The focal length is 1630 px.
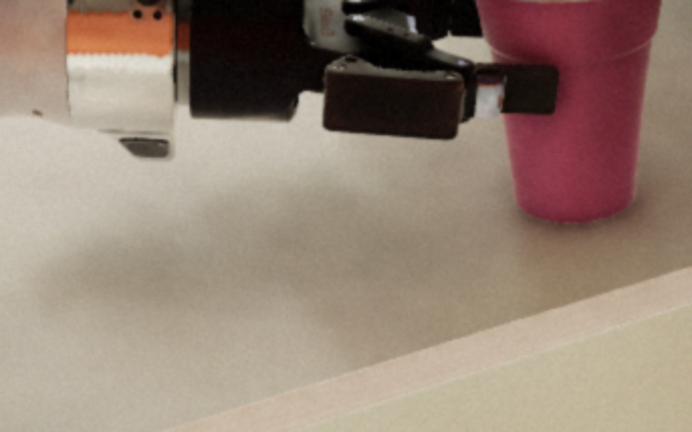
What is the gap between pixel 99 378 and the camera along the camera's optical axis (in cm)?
68.8

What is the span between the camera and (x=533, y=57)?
725 mm

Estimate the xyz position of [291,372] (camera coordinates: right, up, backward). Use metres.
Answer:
(-0.023, -0.065, -0.678)

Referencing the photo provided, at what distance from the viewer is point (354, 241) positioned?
2.544ft

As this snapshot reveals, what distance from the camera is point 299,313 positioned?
0.720 metres

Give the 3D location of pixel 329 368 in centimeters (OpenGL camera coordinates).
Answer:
(-0.7, -6.3, -67.8)

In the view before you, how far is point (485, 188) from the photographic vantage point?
2.662ft

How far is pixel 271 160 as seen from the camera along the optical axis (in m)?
0.865

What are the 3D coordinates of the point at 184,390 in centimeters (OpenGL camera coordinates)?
(-6.7, -7.2, -67.3)

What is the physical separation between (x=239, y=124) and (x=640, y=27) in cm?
26.8

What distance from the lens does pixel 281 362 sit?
685 millimetres

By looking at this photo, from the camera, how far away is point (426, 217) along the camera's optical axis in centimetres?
79.0

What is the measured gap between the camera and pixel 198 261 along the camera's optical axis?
2.533 ft

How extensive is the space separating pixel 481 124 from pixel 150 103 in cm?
22.3
